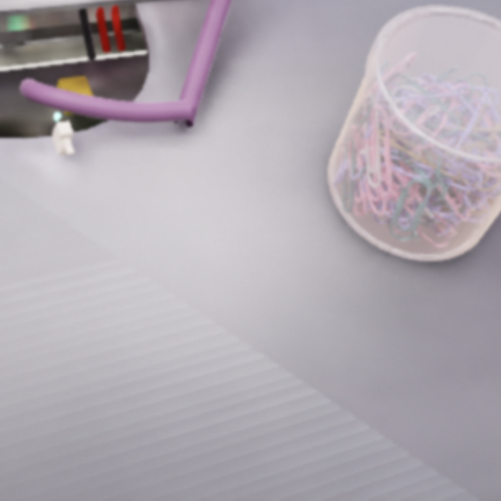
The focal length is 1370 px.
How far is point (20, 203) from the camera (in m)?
0.409
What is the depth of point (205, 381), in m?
0.389
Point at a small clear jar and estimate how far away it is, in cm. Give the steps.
Position in the image: (415, 213)
Edge pixels: (335, 143), (489, 225)
Size in the image = sqrt((489 - 335)^2 + (225 - 143)^2) = 174 px
Physical size: about 5.4 cm
Distance from the camera = focal length * physical size / size in the image = 1370 * 5.4 / 174 = 42.5 cm
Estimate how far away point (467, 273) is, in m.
0.438
